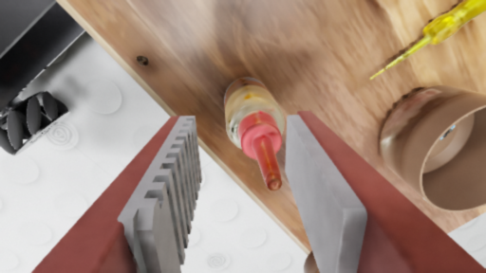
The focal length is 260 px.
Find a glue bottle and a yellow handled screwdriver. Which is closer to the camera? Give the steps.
Glue bottle: at (252, 97), depth ≈ 16.5 cm
Yellow handled screwdriver: at (441, 33), depth ≈ 20.1 cm
Comparison: 16.5 < 20.1
Answer: glue bottle
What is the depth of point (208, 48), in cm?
20.4
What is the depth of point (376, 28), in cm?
21.1
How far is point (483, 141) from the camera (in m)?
0.240
